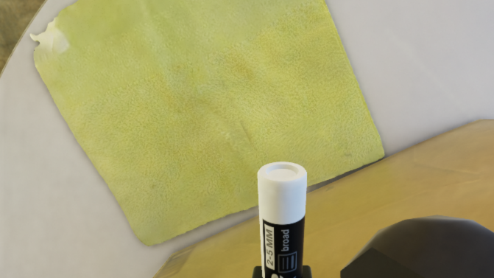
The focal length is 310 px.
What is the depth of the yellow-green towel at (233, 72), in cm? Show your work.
Actual size: about 36.4 cm
Endpoints: (74, 135), (337, 32)
Size in the image = sqrt((337 - 74)^2 + (135 - 32)^2) = 282 px
Distance from the camera = focal length * actual size / size in the image = 310 * 36.4 / 282 = 40.0 cm
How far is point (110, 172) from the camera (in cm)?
41.3
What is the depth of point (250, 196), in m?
0.420
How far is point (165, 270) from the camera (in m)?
0.382
